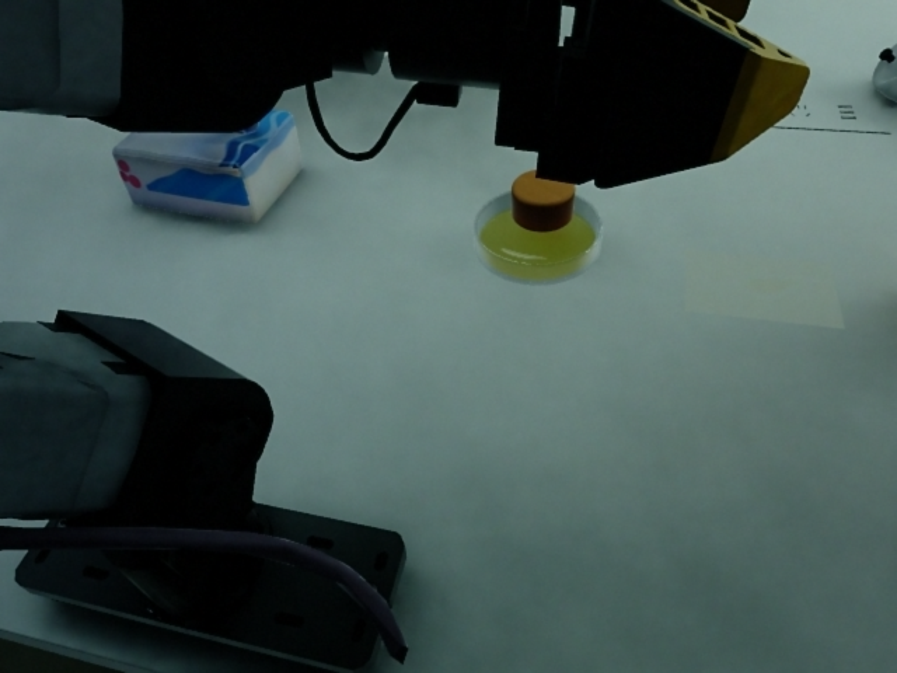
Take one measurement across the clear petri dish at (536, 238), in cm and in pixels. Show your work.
Physical size ≈ 9.8 cm
Edge pixels: (473, 236), (601, 241)
Apparent size = √((601 − 473)² + (241 − 236)²) = 128 px
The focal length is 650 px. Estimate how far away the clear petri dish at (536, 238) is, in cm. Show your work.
Distance from the camera = focal length × physical size ÷ apparent size = 650 × 9.8 ÷ 128 = 49.8 cm
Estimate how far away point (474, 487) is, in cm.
38.5
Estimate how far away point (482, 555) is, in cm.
35.6
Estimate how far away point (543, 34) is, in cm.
21.1
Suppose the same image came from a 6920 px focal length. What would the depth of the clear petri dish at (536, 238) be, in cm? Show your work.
Distance from the camera = focal length × physical size ÷ apparent size = 6920 × 9.8 ÷ 128 = 529.8 cm
